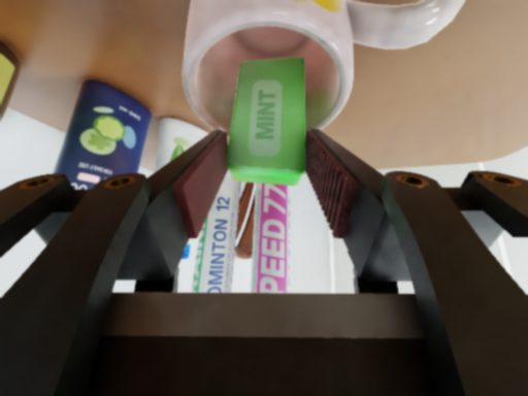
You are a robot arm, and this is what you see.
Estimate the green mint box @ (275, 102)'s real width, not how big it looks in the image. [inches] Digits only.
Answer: 1.8
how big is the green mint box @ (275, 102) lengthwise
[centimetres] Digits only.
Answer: 8.6
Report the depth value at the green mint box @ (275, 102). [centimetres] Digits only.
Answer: 12.3
